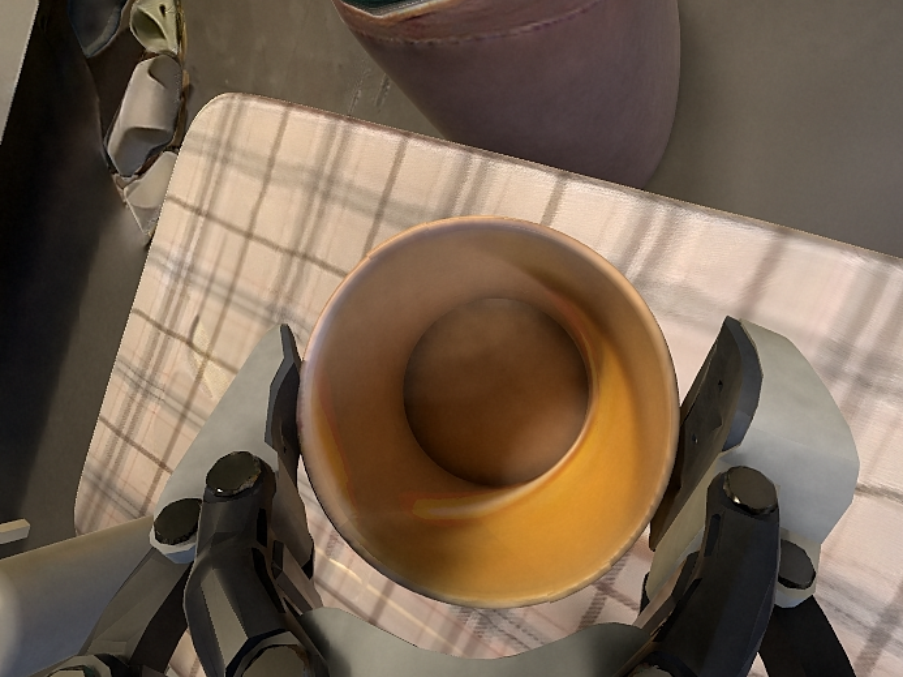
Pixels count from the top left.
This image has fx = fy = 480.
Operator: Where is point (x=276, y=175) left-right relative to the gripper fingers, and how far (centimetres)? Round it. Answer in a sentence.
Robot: The horizontal offset in the image from the tool tip to point (x=276, y=175) is 17 centimetres to the left.
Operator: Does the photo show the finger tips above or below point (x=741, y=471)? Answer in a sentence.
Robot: The finger tips appear above point (x=741, y=471) in the photo.
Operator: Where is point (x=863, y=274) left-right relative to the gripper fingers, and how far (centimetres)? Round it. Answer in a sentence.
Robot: The horizontal offset in the image from the tool tip to point (x=863, y=274) is 16 centimetres to the right.
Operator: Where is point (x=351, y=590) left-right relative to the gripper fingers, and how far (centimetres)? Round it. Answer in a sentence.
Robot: The horizontal offset in the image from the tool tip to point (x=351, y=590) is 9 centimetres to the left.
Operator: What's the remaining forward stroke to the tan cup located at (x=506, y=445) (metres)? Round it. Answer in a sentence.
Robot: Only counting the approach direction, the tan cup located at (x=506, y=445) is forward of the fingertip plane by 0.01 metres.
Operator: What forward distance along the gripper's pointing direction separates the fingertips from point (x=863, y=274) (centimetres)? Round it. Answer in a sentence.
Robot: Only counting the approach direction, point (x=863, y=274) is forward of the fingertip plane by 8 centimetres.
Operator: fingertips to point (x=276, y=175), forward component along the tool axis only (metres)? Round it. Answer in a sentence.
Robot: The gripper's remaining advance to be level with point (x=276, y=175) is 0.22 metres.
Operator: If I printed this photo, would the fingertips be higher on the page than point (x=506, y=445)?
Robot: Yes.
